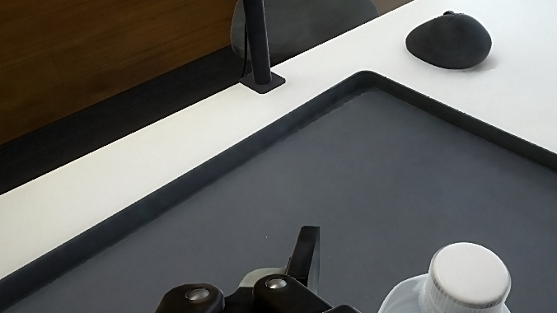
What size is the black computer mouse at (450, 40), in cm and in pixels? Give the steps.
True size ≈ 12.0 cm
Opposite edges: (414, 28), (489, 53)
Size in the image = √((489 − 414)² + (53 − 28)²) = 79 px
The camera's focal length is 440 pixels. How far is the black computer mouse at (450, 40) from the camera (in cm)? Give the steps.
Distance from the camera = focal length × true size ÷ size in the image = 440 × 12.0 ÷ 79 = 66.8 cm
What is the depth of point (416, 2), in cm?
84.2
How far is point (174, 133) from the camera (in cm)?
53.6
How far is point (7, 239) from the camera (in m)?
0.413
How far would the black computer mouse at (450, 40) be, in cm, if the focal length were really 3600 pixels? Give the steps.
Distance from the camera = focal length × true size ÷ size in the image = 3600 × 12.0 ÷ 79 = 546.8 cm
